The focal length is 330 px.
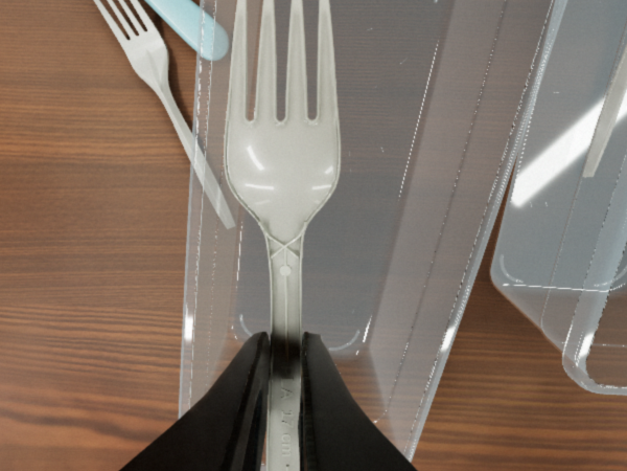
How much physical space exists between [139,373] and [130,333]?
0.132 feet

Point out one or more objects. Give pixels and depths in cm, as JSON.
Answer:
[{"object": "white fork", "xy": [277, 167], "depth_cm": 7.3}]

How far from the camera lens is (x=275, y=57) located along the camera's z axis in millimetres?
74

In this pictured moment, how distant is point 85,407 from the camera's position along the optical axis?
0.960 ft

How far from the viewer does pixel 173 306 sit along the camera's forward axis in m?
0.27

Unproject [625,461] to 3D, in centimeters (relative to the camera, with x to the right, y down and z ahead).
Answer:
(29.0, 21.1, 33.5)

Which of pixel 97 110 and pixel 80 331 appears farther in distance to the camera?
pixel 80 331

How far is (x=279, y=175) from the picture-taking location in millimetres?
74

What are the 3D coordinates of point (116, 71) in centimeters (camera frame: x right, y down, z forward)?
(-13.2, -10.9, 21.1)

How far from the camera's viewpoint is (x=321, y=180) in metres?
0.08

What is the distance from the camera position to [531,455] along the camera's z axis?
0.33 meters

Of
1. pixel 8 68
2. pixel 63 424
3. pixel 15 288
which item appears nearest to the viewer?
pixel 8 68

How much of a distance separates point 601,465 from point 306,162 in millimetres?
443

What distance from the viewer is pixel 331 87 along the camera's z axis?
0.07m

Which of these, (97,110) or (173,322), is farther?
(173,322)

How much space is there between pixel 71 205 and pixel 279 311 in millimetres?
228

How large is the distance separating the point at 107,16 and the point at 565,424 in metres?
0.48

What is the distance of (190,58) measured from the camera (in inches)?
8.33
